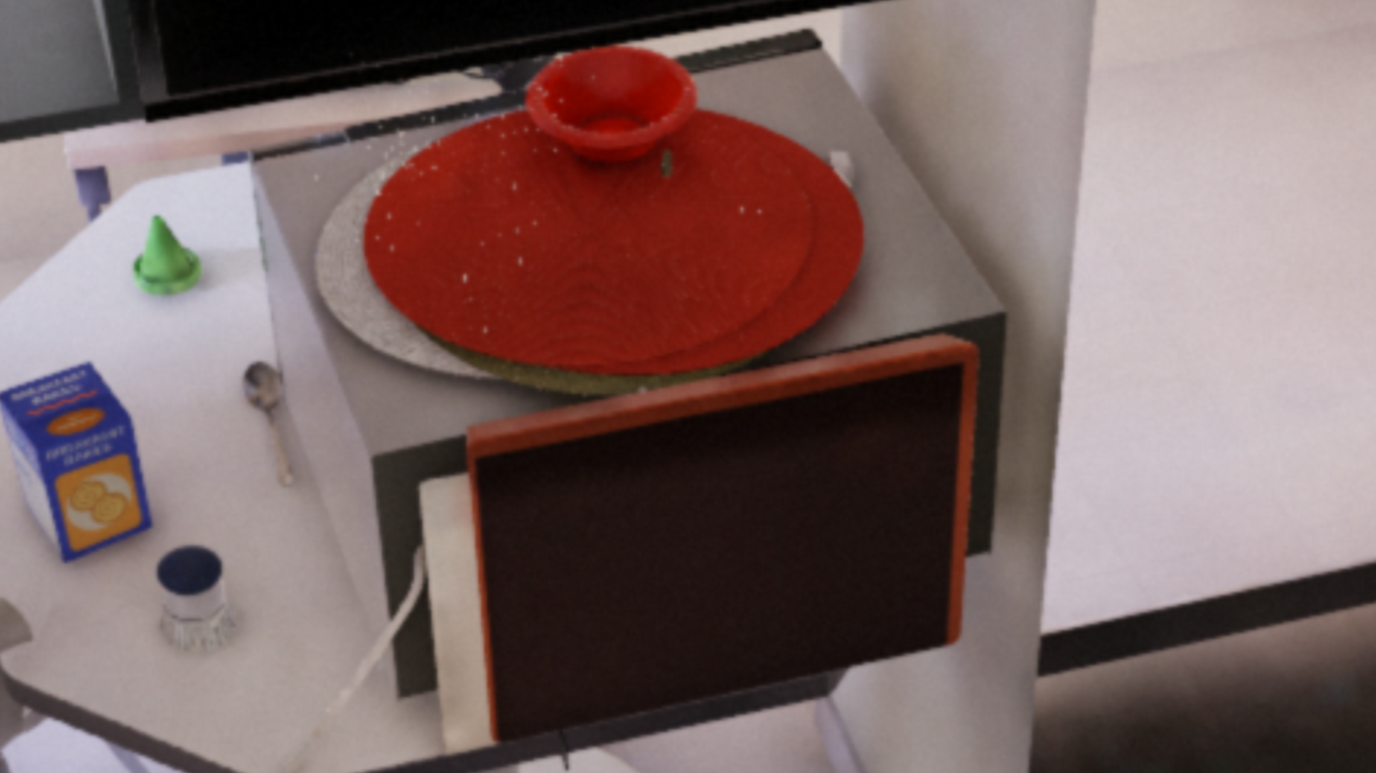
What is the width of the rectangular slab located at (826, 456)? No need to be exact. Answer: Roughly 0.5 m.
I want to know how far the red bowl located at (654, 74) is from the blue food box located at (74, 418). No need to be exact. Answer: Roughly 0.6 m.
How far into the scene is the rectangular slab located at (826, 456), counting from the camera? No need to be exact. Answer: Roughly 2.4 m.
